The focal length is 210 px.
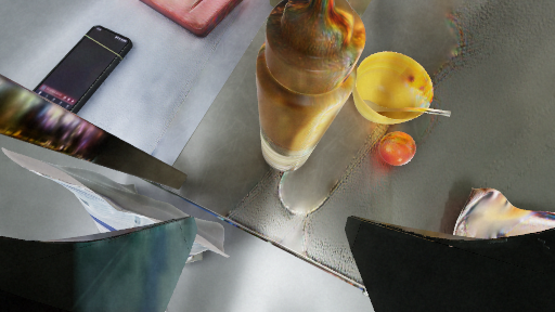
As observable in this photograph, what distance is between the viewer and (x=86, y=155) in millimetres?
148

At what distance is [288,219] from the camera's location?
0.998 feet

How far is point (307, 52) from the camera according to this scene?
0.363 ft

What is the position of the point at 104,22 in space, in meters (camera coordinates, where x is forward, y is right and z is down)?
(0.403, -0.325, -0.252)

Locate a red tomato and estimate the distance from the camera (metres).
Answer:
[396,154], 0.299 metres

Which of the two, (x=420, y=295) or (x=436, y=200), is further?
(x=436, y=200)

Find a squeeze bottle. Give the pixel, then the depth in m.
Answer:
(291,126), 0.161 m

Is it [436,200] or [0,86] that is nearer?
[0,86]

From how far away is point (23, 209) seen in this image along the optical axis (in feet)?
1.012

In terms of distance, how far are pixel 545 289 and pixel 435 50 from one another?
49.4cm

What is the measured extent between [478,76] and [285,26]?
0.461 m

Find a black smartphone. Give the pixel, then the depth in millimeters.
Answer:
(67, 85), 352 millimeters

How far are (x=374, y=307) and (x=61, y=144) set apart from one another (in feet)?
0.624

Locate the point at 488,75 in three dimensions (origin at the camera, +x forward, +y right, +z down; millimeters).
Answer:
(390, 383, -147)

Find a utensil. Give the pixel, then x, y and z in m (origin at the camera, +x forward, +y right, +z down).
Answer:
(446,113), at (0.280, 0.220, -0.056)

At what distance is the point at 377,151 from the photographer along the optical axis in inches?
13.35

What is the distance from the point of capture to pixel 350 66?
117 millimetres

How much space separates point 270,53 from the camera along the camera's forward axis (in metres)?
0.119

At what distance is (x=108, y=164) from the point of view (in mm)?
170

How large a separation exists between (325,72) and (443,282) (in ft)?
0.316
